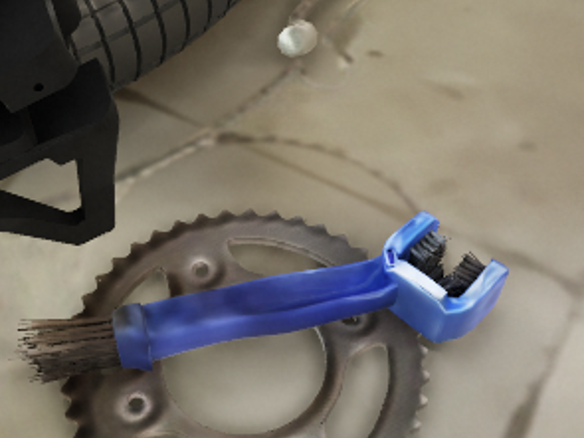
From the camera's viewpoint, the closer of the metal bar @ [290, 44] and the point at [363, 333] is the point at [363, 333].
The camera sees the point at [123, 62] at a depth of 20 in.
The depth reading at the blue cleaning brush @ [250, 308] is 18 in.
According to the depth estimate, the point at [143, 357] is 17 in from the camera.
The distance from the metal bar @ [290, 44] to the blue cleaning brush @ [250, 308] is 7 in.
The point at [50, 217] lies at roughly 12 in from the camera.
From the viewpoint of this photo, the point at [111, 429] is 17 in away.
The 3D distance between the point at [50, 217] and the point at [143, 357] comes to 6 in.
